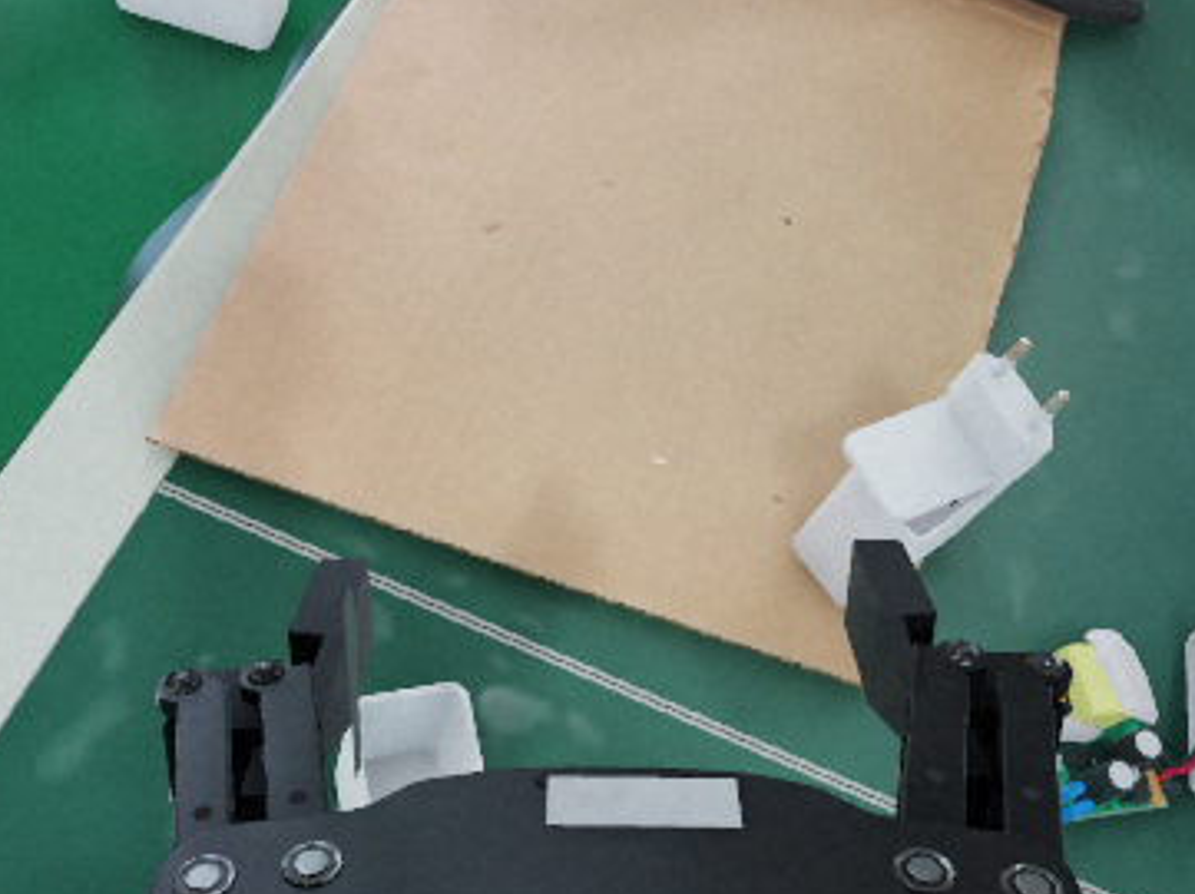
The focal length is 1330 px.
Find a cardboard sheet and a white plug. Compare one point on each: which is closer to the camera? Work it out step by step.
Cardboard sheet: at (604, 302), depth ≈ 46.9 cm
White plug: at (921, 471), depth ≈ 38.7 cm
Compare the depths: 38.7 < 46.9
Closer to the camera: white plug
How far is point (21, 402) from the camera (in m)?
0.411
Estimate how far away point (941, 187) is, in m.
0.537
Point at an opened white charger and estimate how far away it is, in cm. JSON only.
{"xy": [1100, 736], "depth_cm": 42.4}
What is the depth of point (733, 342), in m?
0.473
